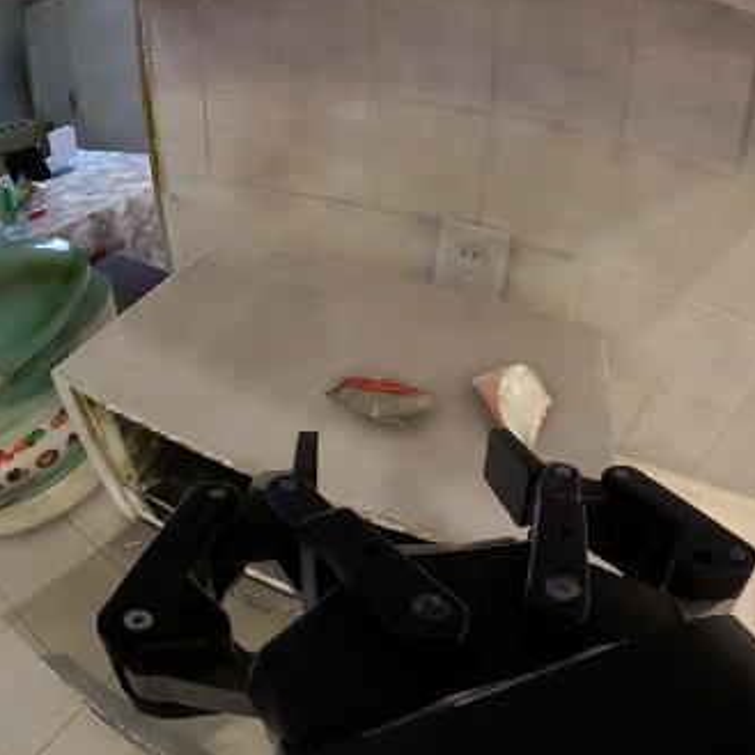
The three-part move needed to put the fingertips on point <586, 262> is 8.1 inches right, 2.6 inches up and 8.0 inches forward.
Measured left/right from the fingertips, the small curved packet @ <510, 386> sits 2.9 inches right.
The end effector reaches point <427, 56> with its fingertips after moving 2.3 inches right, 9.6 inches up and 8.3 inches forward.
In the pointing direction, the distance still to close between the jaws and the small curved packet @ <510, 386> is 2.8 inches.
